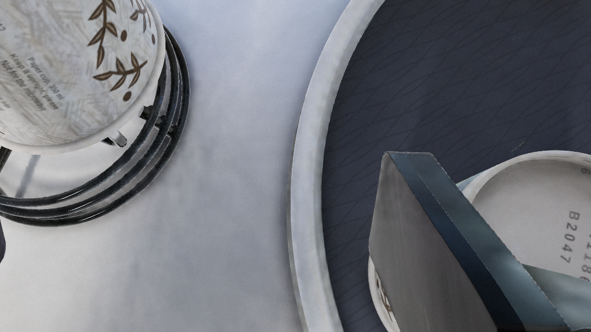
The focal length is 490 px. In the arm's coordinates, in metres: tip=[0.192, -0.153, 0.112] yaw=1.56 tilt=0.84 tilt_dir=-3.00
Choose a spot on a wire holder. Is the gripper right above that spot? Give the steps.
Wire holder: at (4, 202)
Spot straight below the gripper: (278, 272)
Offset right in the image ≈ -0.153 m
Offset up in the image ≈ 0.038 m
Image right, in the arm's axes = (cos(yaw), sin(yaw)) = (cos(1.56), sin(1.56)) = (0.011, 1.000)
Image up, in the arm's axes = (-sin(yaw), cos(yaw)) = (-1.000, 0.011)
Move = offset right × image right + offset up × image up = -0.153 × (0.011, 1.000) + 0.038 × (-1.000, 0.011) = (-0.040, -0.153) m
Goal = tip + move = (0.192, -0.153) + (-0.040, -0.153) = (0.152, -0.306) m
Length of the move = √((-0.040)² + (-0.153)²) = 0.158 m
Lined up (within 0.02 m)? 0.158 ≥ 0.02, so no
